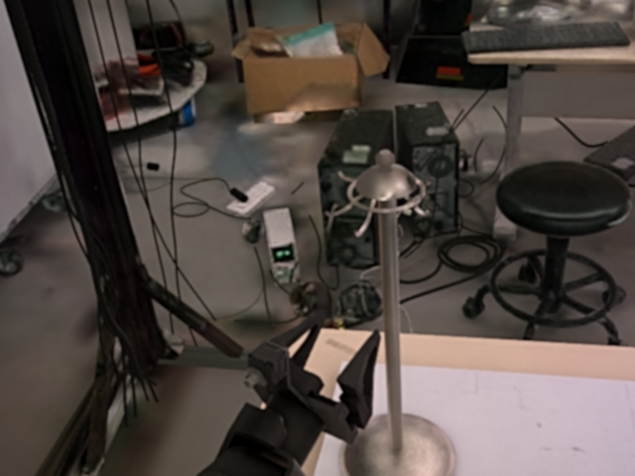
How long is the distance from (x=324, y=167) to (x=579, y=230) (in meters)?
0.759

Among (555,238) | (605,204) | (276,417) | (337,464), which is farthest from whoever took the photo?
(555,238)

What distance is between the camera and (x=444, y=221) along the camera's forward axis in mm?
2471

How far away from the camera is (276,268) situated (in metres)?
2.310

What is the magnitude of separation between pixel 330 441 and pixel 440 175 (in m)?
1.486

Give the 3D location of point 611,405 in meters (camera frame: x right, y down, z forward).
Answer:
(0.389, 0.221, 1.021)

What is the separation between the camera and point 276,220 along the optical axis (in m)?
2.372

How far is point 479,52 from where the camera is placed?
81.08 inches

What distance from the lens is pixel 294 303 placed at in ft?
7.206

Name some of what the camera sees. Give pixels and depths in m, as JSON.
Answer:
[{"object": "keyboard", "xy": [501, 43], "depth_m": 2.065}, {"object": "black stool", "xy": [575, 188], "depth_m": 1.841}, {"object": "power supply", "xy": [288, 249], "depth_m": 2.278}, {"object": "metal utensil stand", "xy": [398, 440], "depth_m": 0.947}, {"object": "white socket strip", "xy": [258, 199], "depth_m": 2.726}]

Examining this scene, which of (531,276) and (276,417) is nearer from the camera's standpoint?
(276,417)

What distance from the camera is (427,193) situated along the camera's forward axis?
7.891 ft

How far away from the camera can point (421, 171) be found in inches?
92.82

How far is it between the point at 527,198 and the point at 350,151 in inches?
24.06

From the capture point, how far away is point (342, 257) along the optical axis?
237.3cm

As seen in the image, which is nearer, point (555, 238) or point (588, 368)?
point (588, 368)

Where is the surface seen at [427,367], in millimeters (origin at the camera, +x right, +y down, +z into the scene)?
(157, 185, 1107)

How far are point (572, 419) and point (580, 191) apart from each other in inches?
36.93
